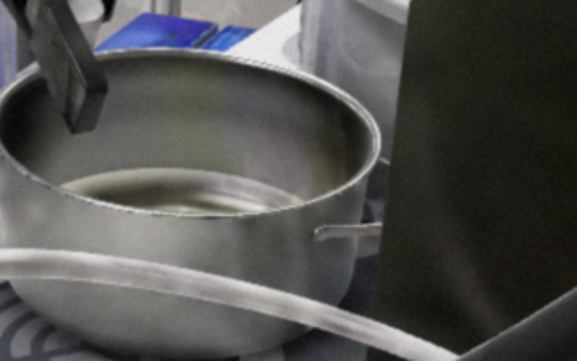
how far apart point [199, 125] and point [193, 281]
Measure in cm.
28.9 centimeters
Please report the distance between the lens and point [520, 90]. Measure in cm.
25.7 centimeters
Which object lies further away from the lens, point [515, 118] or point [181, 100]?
point [181, 100]
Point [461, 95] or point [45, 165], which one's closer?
point [461, 95]
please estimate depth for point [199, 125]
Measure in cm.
53.2 centimeters
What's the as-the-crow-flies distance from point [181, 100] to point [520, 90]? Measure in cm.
28.2 centimeters
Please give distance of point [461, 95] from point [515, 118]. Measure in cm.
1.0 centimeters
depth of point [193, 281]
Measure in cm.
24.6 centimeters
